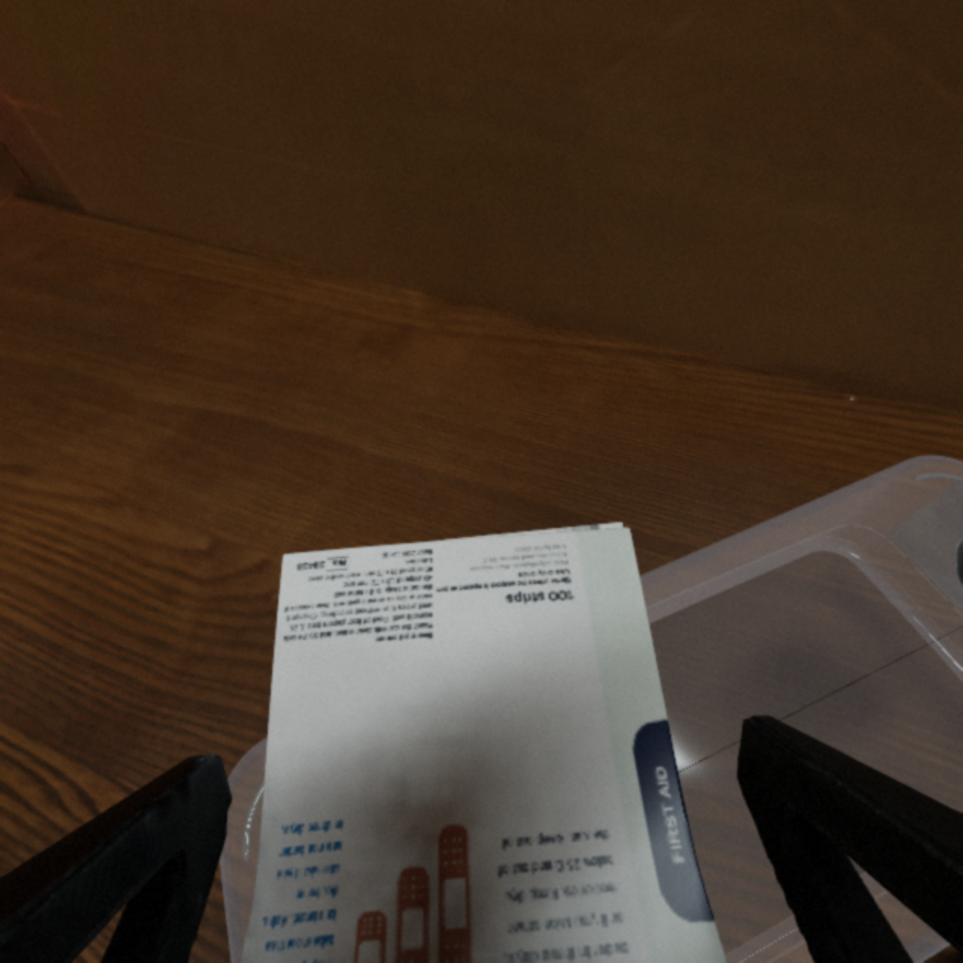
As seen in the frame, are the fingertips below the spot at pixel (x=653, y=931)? No.
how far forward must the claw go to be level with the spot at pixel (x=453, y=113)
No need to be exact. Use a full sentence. Counting only the direction the gripper points, the spot at pixel (x=453, y=113) is ahead of the jaw tips by 0.29m.
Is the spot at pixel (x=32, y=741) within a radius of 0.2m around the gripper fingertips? No
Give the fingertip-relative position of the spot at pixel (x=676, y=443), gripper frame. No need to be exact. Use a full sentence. The three-part move needed to put the fingertips on the spot at pixel (x=676, y=443) is 0.13m right, 0.00m up and 0.25m forward.
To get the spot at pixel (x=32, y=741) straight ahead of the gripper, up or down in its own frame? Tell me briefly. Move the gripper down.
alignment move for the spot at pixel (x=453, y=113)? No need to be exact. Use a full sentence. Before approaching the spot at pixel (x=453, y=113), the arm must first move 0.01m left and 0.19m up.
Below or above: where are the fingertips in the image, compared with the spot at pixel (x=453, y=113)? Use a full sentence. In the image, the fingertips are below the spot at pixel (x=453, y=113).
